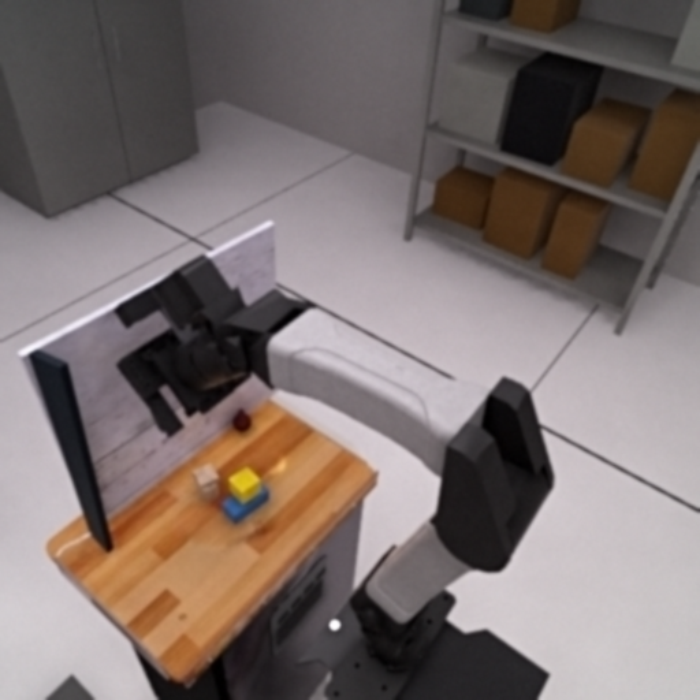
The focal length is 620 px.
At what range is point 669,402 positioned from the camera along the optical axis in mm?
2180

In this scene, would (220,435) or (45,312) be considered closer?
(220,435)

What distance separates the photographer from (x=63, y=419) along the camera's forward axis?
69.7cm

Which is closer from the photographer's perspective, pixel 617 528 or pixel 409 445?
pixel 409 445

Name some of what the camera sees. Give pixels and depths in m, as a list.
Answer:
- yellow cube block (248, 486): 0.878 m
- blue rectangular block (231, 507): 0.887 m

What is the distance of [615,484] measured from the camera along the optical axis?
1907 mm

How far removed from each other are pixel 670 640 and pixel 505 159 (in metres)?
1.678

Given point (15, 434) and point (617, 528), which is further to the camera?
point (15, 434)

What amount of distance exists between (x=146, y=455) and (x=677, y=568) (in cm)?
151.9

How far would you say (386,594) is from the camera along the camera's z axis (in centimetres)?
64.1

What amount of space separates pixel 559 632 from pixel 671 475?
695mm

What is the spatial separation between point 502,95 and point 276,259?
1.117 meters

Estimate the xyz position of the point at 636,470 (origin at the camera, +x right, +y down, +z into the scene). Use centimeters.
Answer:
(90.3, 38.1, 195.0)

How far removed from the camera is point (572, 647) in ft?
5.038

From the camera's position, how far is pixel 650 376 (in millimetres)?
2273

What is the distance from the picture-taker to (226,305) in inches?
23.18

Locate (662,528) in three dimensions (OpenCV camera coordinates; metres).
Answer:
(0.909, 0.519, 1.801)

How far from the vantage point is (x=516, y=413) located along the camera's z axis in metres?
0.461
